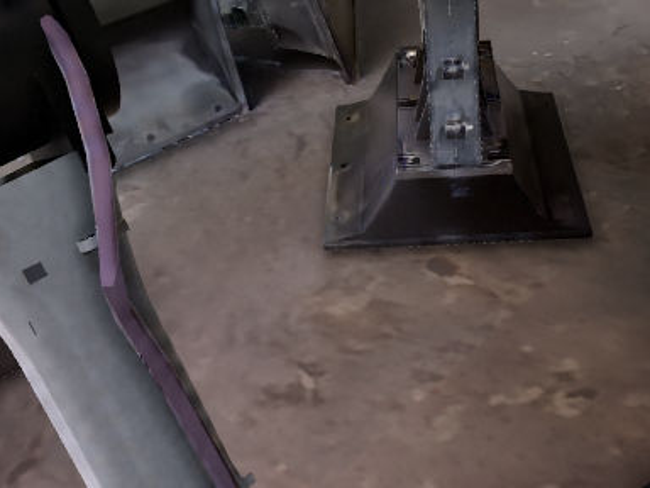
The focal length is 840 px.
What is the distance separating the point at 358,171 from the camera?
2.663 feet

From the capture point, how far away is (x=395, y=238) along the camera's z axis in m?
0.74

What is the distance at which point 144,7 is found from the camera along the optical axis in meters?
0.90

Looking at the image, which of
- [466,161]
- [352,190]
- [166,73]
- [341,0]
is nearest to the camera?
[466,161]

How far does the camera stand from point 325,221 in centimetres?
76.8

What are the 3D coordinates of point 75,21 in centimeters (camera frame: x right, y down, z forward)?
(-8.1, -7.2, 26.7)

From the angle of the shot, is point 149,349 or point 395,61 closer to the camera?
point 149,349

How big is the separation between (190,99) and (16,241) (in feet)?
2.17

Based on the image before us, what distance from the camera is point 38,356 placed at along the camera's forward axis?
27.2cm

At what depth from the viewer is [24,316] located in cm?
26.8

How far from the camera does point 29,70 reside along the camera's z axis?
0.26 m

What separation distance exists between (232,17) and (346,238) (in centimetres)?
35.8

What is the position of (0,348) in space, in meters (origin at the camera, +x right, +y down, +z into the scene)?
(-0.254, 0.082, 0.646)

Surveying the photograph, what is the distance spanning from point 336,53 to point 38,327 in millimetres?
728

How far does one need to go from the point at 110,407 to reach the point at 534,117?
663 millimetres

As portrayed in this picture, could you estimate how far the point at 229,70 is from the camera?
91.3 cm

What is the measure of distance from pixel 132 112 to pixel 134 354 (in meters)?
0.64

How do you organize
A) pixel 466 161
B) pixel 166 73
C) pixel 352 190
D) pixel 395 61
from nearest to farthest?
pixel 466 161 < pixel 352 190 < pixel 395 61 < pixel 166 73

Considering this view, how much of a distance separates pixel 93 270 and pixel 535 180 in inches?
21.79

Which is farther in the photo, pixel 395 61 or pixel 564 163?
pixel 395 61

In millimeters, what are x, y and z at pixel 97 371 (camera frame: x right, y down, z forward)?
(-77, 43, 279)

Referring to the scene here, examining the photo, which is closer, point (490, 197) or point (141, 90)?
point (490, 197)

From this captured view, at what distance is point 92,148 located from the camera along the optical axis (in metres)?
0.26
